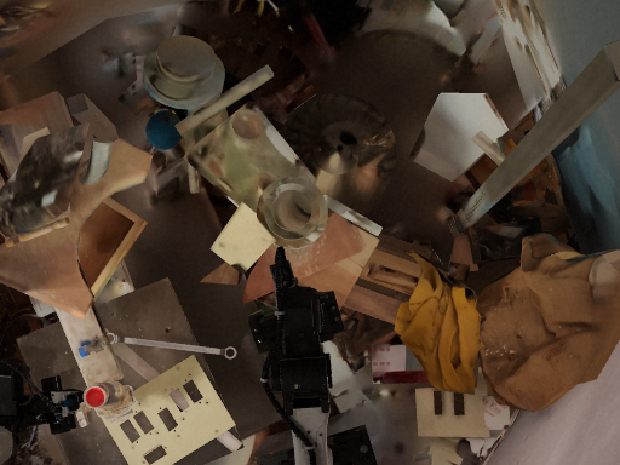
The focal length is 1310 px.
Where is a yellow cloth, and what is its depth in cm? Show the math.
Pixel: (449, 328)
Edge pixels: (432, 384), (443, 274)
Size in pixels = √((443 - 432)² + (384 - 274)²) = 111 px
Physical size ≈ 23.7 cm
Distance = focal length × physical size / size in pixels = 1310 × 23.7 / 111 = 279.7 cm
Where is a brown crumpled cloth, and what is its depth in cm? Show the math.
Pixel: (549, 340)
Edge pixels: (547, 234), (547, 406)
Size in pixels = 406 - 234 = 172 px
Physical size ≈ 33.8 cm
Distance = focal length × physical size / size in pixels = 1310 × 33.8 / 172 = 257.4 cm
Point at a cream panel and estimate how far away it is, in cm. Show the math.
Pixel: (210, 417)
Edge pixels: (118, 448), (214, 390)
Size in pixels = √((214 - 118)² + (448 - 390)²) = 112 px
Physical size ≈ 20.5 cm
Distance = focal length × physical size / size in pixels = 1310 × 20.5 / 112 = 239.8 cm
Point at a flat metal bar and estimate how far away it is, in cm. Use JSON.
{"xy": [116, 346], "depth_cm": 242.7}
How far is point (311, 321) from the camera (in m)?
1.89
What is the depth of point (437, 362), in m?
2.64
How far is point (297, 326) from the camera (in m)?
1.89
